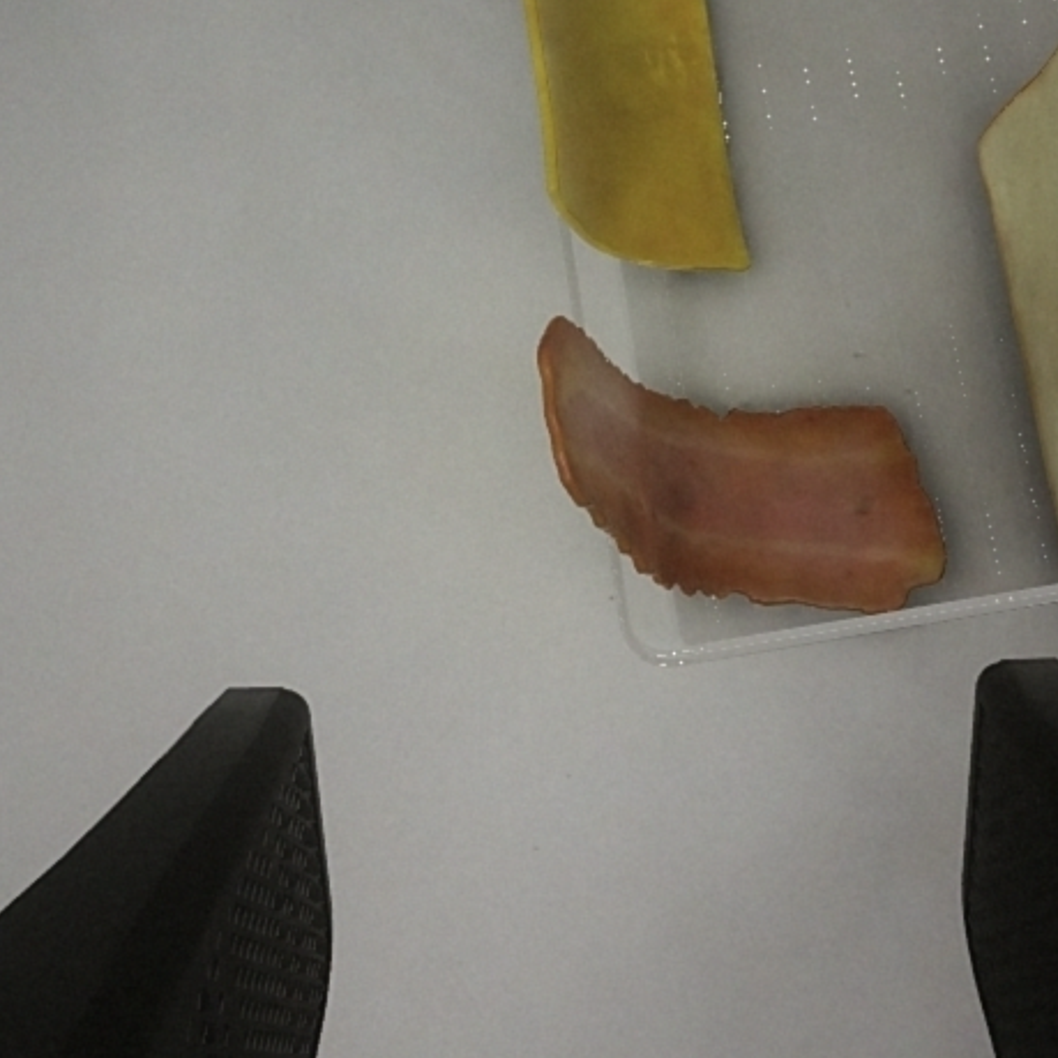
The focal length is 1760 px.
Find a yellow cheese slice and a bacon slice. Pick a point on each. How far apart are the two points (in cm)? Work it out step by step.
Yellow cheese slice: pixel (623, 201), depth ≈ 41.3 cm
Bacon slice: pixel (773, 522), depth ≈ 41.5 cm
Offset across the image ≈ 8.3 cm
Depth offset = 41.5 - 41.3 = 0.2 cm
Distance = √(offset across the image² + depth offset²) = √(8.3² + 0.2²) = 8.3 cm
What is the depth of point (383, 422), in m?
0.441
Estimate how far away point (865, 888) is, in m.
0.403
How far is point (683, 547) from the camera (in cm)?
40.6
